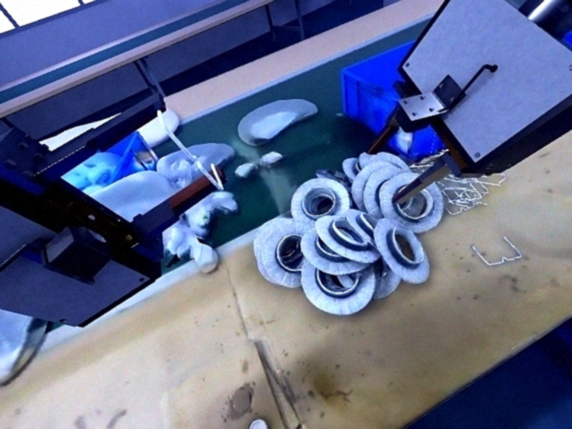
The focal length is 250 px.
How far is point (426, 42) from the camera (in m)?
0.236
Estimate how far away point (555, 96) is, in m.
0.161
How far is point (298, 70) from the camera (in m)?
1.221
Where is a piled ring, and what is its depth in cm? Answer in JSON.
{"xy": [343, 199], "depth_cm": 51.7}
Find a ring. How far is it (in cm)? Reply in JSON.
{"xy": [420, 273], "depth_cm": 42.8}
